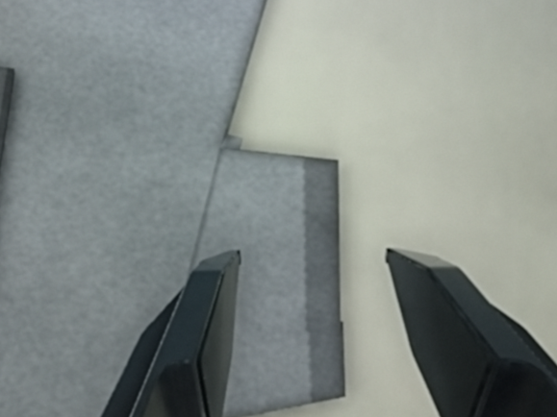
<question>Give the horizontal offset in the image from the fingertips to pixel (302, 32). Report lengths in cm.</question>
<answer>Left by 0.2 centimeters.</answer>
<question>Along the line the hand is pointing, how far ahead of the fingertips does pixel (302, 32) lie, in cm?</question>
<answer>8.0 centimeters.</answer>
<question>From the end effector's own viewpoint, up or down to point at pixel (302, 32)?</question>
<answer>Up.</answer>
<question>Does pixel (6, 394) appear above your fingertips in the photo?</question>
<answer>No.</answer>
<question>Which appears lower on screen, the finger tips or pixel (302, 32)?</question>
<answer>The finger tips.</answer>
